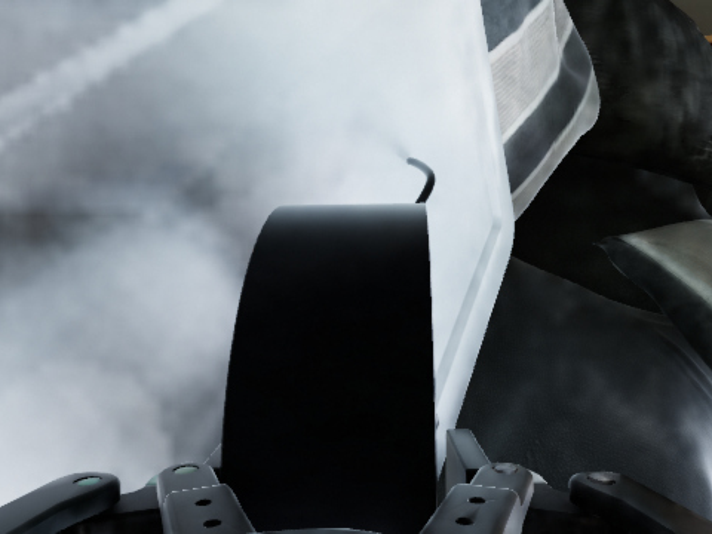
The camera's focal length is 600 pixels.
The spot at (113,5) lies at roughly 18.0 centimeters from the camera.
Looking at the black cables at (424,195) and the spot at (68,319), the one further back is the black cables at (424,195).
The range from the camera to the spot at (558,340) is 60.2 centimeters.
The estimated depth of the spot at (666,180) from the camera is 108.5 centimeters.
